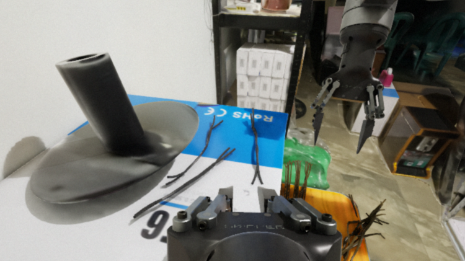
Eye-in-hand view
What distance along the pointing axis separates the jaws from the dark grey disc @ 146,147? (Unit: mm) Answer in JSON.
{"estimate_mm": 65}
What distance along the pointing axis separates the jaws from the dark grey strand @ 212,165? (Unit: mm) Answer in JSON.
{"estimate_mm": 80}
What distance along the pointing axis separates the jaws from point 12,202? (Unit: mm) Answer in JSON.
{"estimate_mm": 32}
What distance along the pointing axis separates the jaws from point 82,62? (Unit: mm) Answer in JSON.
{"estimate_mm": 18}
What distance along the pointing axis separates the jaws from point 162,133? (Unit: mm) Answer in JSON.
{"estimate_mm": 89}
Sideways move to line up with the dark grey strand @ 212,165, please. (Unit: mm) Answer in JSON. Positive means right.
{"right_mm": -44}
